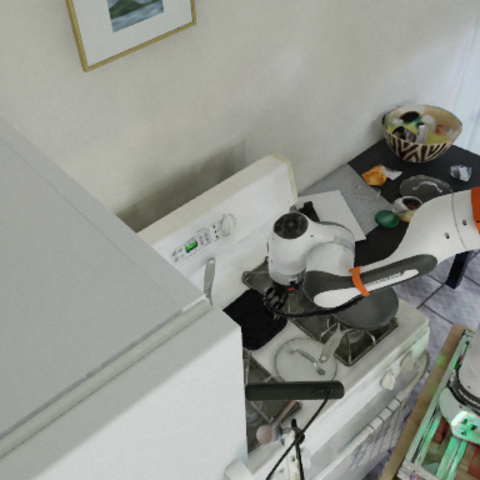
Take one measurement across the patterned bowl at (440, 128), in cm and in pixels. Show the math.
Real size ≈ 30.5 cm
Edge pixels: (383, 133), (460, 133)
Size in pixels = 460 - 383 = 77 px
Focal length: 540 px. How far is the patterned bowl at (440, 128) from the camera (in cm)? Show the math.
Distance from the camera = focal length · real size / size in pixels = 540 · 30.5 / 77 = 213.9 cm
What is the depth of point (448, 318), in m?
2.63
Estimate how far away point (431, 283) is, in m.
2.80
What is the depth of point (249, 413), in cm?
141.1
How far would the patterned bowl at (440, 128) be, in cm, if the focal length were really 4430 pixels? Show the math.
Distance from the camera = focal length · real size / size in pixels = 4430 · 30.5 / 77 = 1754.7 cm
